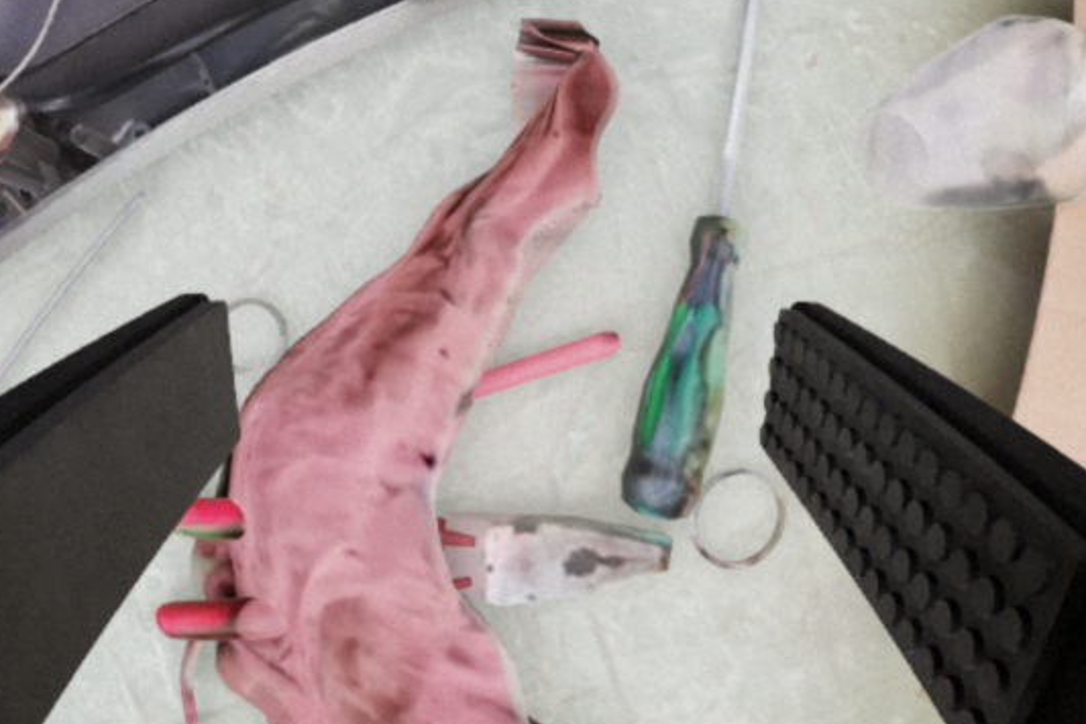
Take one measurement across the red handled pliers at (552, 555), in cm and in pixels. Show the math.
Physical size ≈ 3.3 cm
Endpoints: (551, 599), (554, 516)
Size in pixels = √((554 - 551)² + (599 - 516)²) = 83 px
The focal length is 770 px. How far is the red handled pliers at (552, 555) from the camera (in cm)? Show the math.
Distance = focal length · physical size / size in pixels = 770 · 3.3 / 83 = 30.6 cm
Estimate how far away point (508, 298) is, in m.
0.259
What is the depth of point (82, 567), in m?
0.059
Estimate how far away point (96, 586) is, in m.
0.062
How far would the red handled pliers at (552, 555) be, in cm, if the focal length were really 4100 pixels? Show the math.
Distance = focal length · physical size / size in pixels = 4100 · 3.3 / 83 = 163.0 cm
